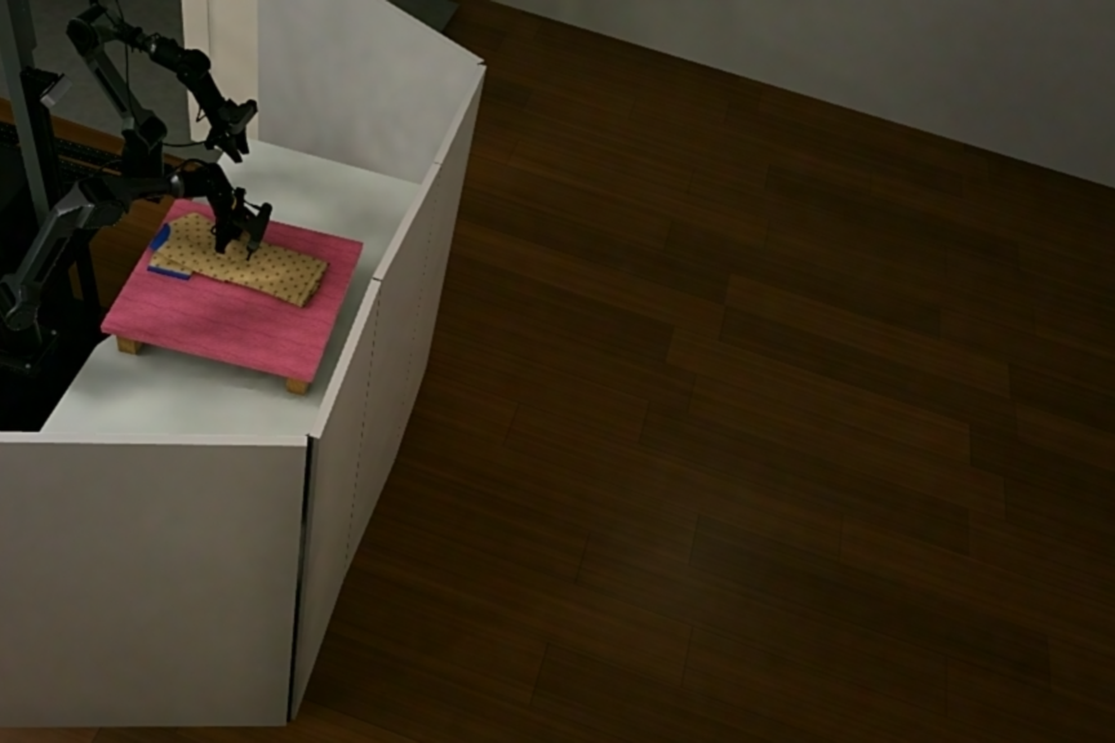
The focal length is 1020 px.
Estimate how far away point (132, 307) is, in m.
2.234
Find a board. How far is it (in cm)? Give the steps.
Position in the image: (272, 329)
Edges: (134, 270), (335, 319)
Size in pixels = √((335 − 134)² + (319 − 270)²) = 207 px
Real size ≈ 47.0 cm
Depth = focal length × real size ÷ size in pixels = 1020 × 47.0 ÷ 207 = 231.6 cm
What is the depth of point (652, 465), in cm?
324.4
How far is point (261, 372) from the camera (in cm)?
229.9
